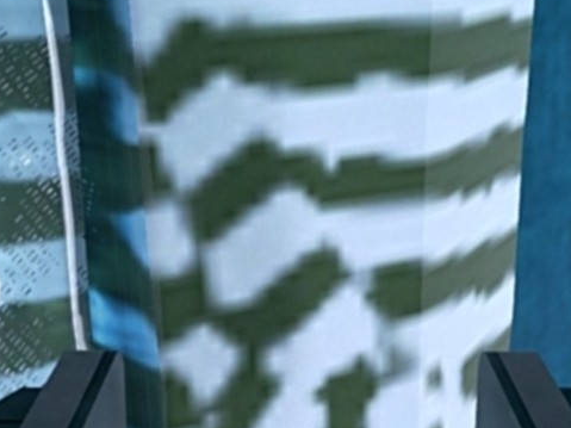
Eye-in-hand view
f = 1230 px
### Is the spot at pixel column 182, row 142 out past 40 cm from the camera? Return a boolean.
false

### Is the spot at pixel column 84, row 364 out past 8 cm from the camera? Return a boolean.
true

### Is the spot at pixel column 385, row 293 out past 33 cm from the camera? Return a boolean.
false

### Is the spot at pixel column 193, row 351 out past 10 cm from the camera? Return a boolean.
true

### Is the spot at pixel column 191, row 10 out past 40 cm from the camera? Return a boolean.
false

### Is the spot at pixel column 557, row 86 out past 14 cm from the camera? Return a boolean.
true

